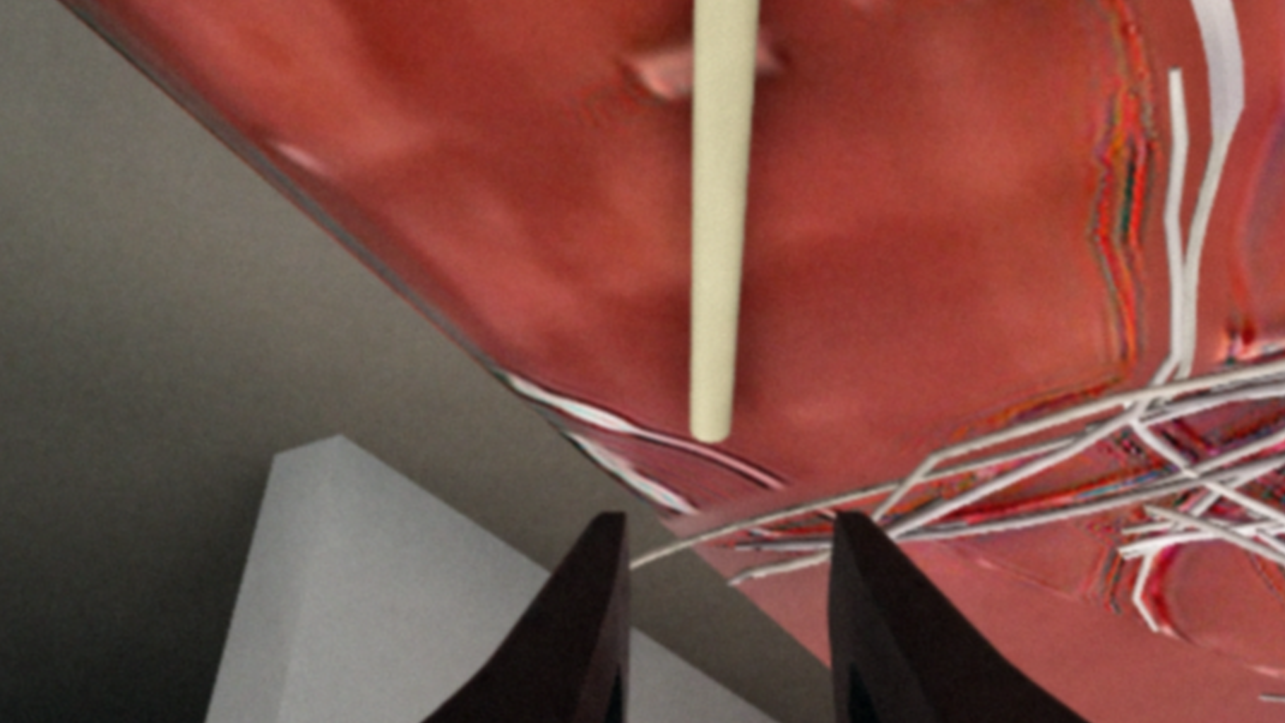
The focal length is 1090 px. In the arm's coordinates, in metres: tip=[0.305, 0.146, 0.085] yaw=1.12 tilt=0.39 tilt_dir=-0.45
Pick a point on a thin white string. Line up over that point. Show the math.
Thin white string: pixel (1223, 49)
Where the gripper would land: (721, 182)
Error right in the image: about 0.060 m
Error up in the image: about 0.020 m
Image right, in the arm's axes = (cos(yaw), sin(yaw)) = (cos(1.12), sin(1.12)) = (0.436, 0.900)
Image up, in the arm's axes = (-sin(yaw), cos(yaw)) = (-0.900, 0.436)
Move = error right * image right + error up * image up = 0.060 * (0.436, 0.900) + 0.020 * (-0.900, 0.436) = (0.008, 0.063) m
Goal = tip + move = (0.305, 0.146) + (0.008, 0.063) = (0.313, 0.209) m
Distance to move = sqrt(0.008^2 + 0.063^2) = 0.064 m
Lined up before moving (within 0.02 m)? 0.064 >= 0.02, so no
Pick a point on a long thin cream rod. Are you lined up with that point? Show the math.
Long thin cream rod: pixel (716, 39)
Where the gripper would land: (721, 182)
Error right in the image: about -0.001 m
Error up in the image: about 0.024 m
Image right, in the arm's axes = (cos(yaw), sin(yaw)) = (cos(1.12), sin(1.12)) = (0.436, 0.900)
Image up, in the arm's axes = (-sin(yaw), cos(yaw)) = (-0.900, 0.436)
Move = error right * image right + error up * image up = -0.001 * (0.436, 0.900) + 0.024 * (-0.900, 0.436) = (-0.022, 0.010) m
Goal = tip + move = (0.305, 0.146) + (-0.022, 0.010) = (0.283, 0.156) m
Distance to move = sqrt((-0.022)^2 + 0.010^2) = 0.024 m
Lined up (within 0.02 m)? 0.024 >= 0.02, so no
